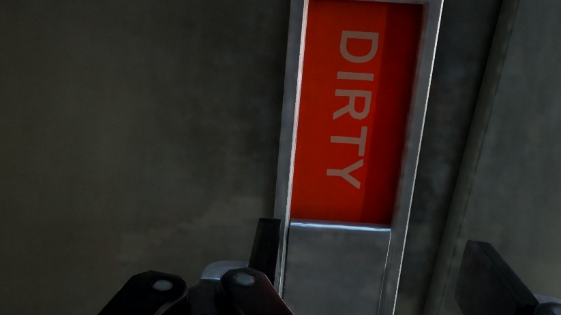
camera to the spot at (366, 184) distance pls
Looks like 186 millimeters.
Give me the range from the camera to the spot at (499, 279).
The spot at (499, 279) sits about 138 millimeters away.
I'd like to know the distance between the spot at (105, 84) and the spot at (97, 237).
Around 62 millimeters, point to point.
Find the distance between the spot at (499, 279) and the spot at (95, 9).
About 154 millimeters apart.
What distance separates the spot at (105, 84) from the camera?
That's 183 millimeters.
